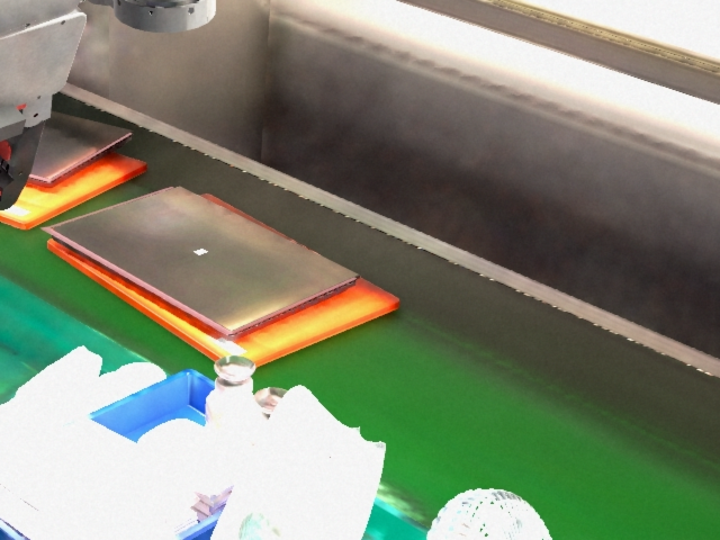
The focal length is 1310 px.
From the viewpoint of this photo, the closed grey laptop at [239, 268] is one hundred sixty-four centimetres away.
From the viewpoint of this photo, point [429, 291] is one hundred sixty-nine centimetres away.
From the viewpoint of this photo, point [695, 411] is one hundred forty-nine centimetres away.
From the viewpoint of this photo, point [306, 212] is one hundred eighty-eight centimetres away.
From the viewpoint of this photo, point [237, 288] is one hundred fifty-nine centimetres away.
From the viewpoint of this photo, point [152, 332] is one hundred fifty-four centimetres away.
